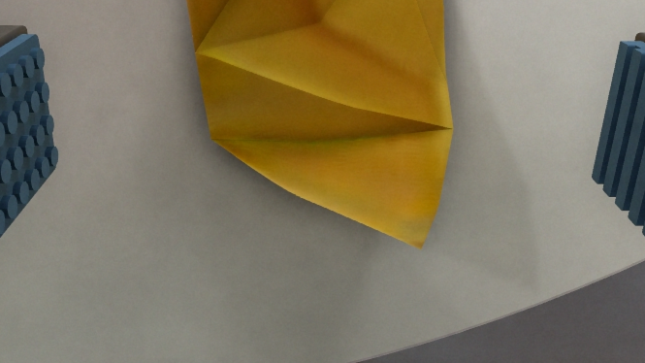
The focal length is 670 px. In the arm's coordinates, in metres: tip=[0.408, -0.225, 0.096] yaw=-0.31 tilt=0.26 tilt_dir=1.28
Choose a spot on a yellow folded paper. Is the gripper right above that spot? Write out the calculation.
Yellow folded paper: at (326, 104)
Going straight down, the gripper lands at: (320, 76)
Error right in the picture ≈ 0.001 m
Error up in the picture ≈ -0.006 m
Picture right, in the arm's axes = (cos(yaw), sin(yaw)) = (cos(-0.31), sin(-0.31)) = (0.952, -0.305)
Picture up, in the arm's axes = (-sin(yaw), cos(yaw)) = (0.305, 0.952)
Move = error right * picture right + error up * picture up = 0.001 * (0.952, -0.305) + (-0.006) * (0.305, 0.952) = (-0.001, -0.006) m
New position = tip + move = (0.408, -0.225) + (-0.001, -0.006) = (0.407, -0.231) m
Length of the move = sqrt((-0.001)^2 + (-0.006)^2) = 0.006 m
Lined up (within 0.02 m)? 0.006 < 0.02, so yes
